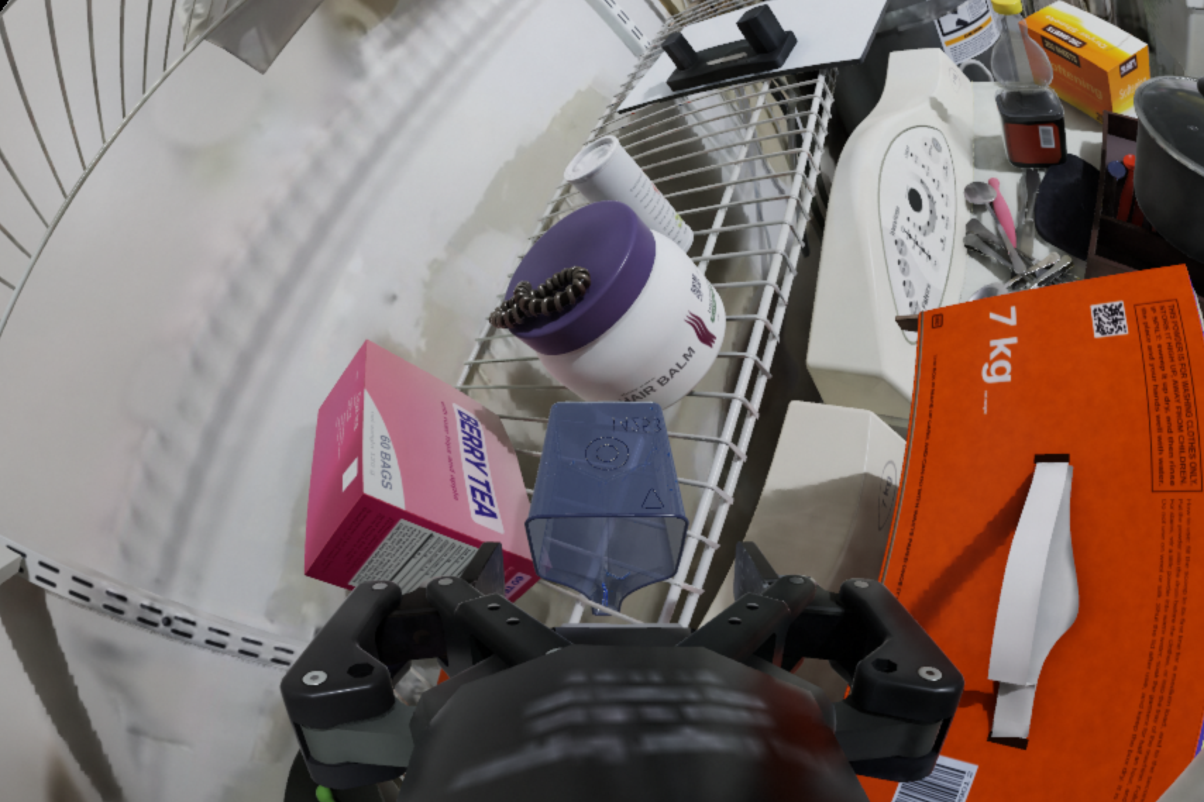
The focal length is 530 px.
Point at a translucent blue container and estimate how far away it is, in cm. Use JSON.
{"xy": [591, 451], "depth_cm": 21.8}
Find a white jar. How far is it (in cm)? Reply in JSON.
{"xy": [664, 346], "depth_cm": 25.4}
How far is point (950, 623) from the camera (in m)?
0.18
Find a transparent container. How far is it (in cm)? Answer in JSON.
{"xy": [1029, 113], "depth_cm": 40.0}
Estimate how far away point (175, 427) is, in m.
0.32
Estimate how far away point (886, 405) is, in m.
0.50
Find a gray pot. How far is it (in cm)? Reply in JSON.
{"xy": [1146, 207], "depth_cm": 29.6}
